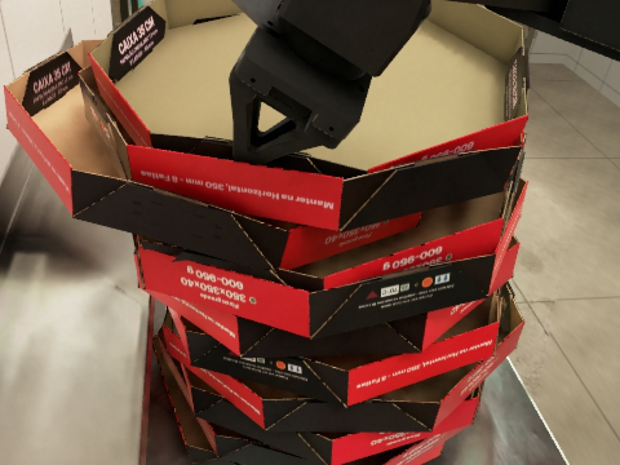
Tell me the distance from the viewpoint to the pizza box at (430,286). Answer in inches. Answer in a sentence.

The pizza box at (430,286) appears at a camera distance of 16.9 inches.

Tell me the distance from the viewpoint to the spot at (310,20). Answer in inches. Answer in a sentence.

The spot at (310,20) appears at a camera distance of 10.7 inches.

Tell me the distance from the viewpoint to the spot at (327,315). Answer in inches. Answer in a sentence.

The spot at (327,315) appears at a camera distance of 16.3 inches.

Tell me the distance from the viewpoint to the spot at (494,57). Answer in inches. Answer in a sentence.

The spot at (494,57) appears at a camera distance of 22.6 inches.

